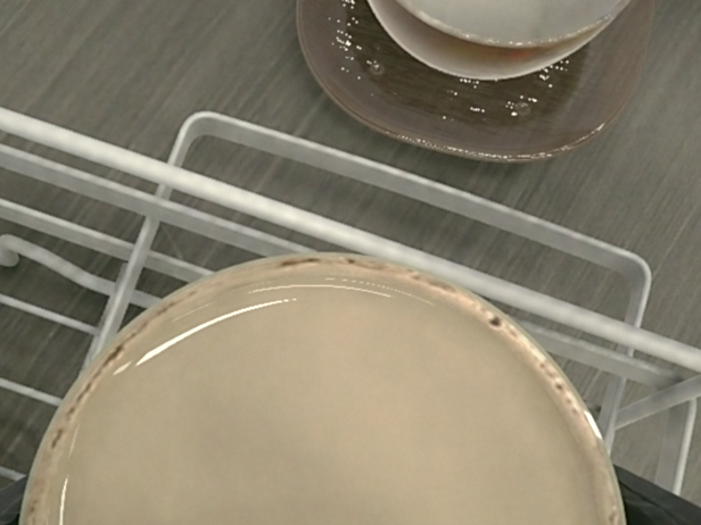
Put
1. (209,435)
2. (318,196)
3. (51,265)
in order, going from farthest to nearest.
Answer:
(318,196) > (51,265) > (209,435)

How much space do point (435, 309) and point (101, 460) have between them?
0.046 m

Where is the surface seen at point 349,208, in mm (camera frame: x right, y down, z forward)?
(0, -22, 383)

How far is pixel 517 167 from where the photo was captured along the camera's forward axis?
0.396 meters

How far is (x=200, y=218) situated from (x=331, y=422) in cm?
14.9

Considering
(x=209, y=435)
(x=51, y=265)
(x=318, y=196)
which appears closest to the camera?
(x=209, y=435)

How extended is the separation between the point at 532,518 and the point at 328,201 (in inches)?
10.93

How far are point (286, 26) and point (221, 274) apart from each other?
0.304m

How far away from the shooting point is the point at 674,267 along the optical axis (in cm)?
38.8

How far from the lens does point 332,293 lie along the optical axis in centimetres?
12.1

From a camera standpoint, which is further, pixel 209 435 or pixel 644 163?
pixel 644 163

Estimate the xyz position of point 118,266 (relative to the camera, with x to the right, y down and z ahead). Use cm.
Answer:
(-9.1, 0.2, 36.6)

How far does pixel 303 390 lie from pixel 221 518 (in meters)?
0.019

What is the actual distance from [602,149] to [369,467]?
314mm

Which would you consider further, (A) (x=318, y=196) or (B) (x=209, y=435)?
(A) (x=318, y=196)

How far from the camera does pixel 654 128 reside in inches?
16.05

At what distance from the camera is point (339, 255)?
12.2 centimetres

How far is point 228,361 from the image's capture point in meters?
0.119

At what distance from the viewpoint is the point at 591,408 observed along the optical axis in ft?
1.005

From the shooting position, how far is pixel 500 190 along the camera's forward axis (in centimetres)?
39.2

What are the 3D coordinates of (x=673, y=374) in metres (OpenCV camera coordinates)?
(0.088, 0.031, 0.255)

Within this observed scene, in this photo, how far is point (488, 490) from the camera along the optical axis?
0.374ft
